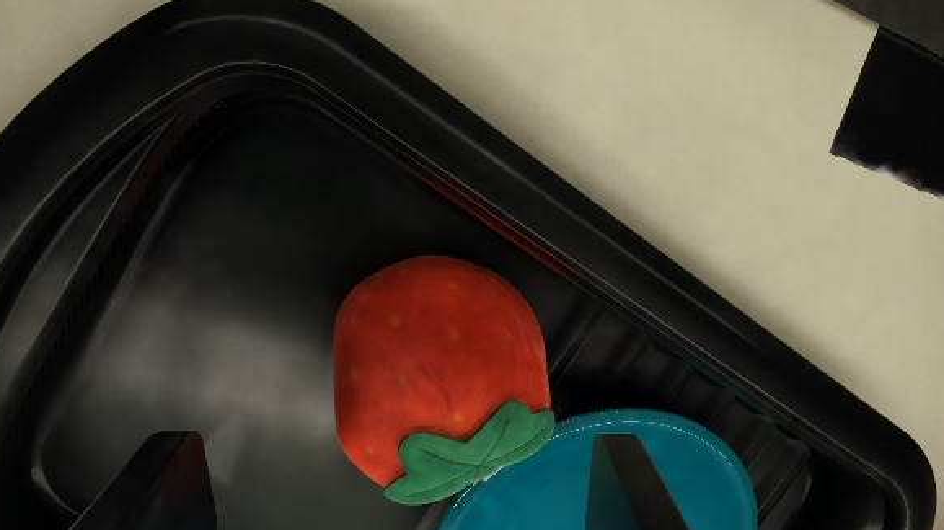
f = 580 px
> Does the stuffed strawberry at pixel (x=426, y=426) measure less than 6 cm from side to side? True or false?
true
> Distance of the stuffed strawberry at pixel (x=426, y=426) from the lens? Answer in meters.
0.113 m
